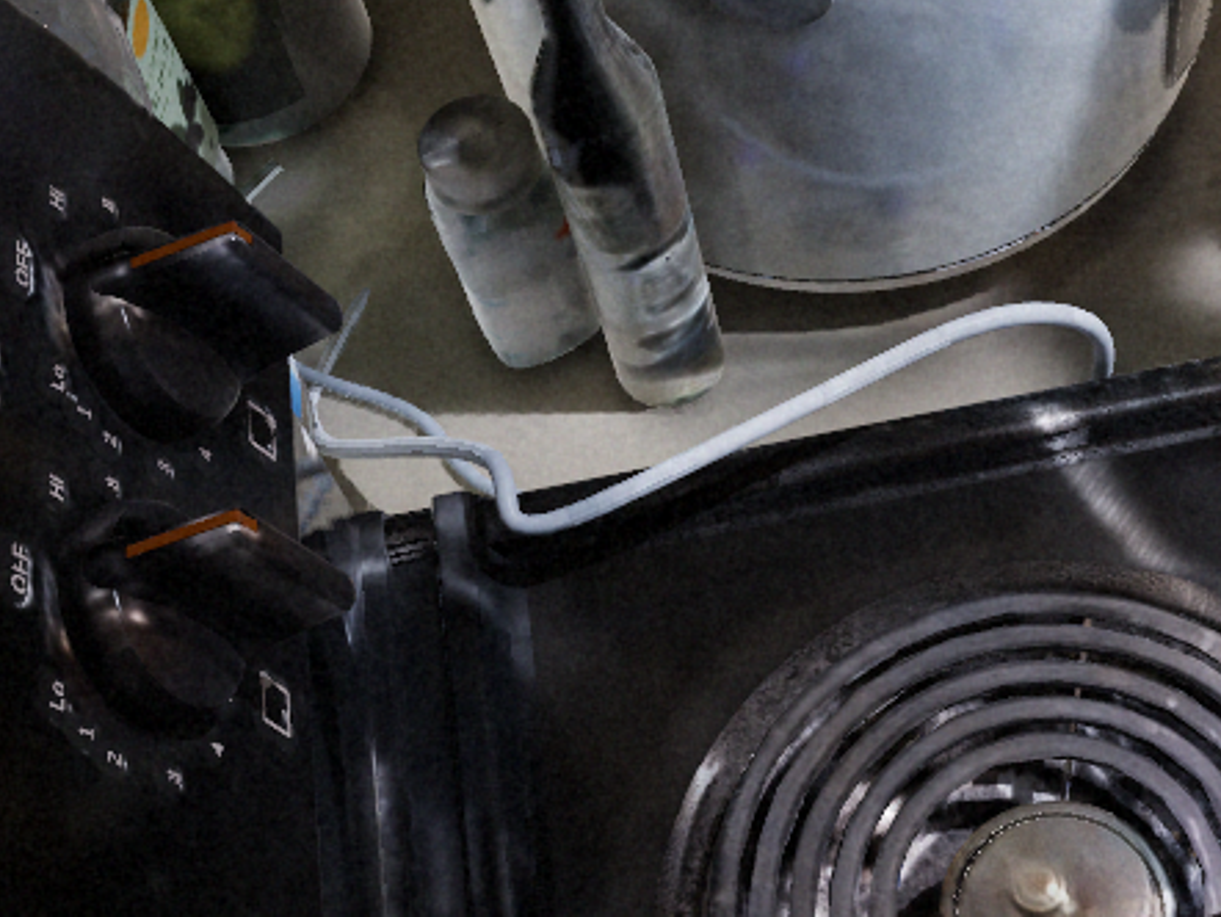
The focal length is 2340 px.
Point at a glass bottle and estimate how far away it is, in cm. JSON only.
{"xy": [575, 70], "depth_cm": 65.6}
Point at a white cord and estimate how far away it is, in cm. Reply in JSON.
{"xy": [827, 396], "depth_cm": 68.9}
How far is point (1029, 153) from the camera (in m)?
0.748
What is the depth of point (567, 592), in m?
0.720
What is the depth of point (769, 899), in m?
0.647
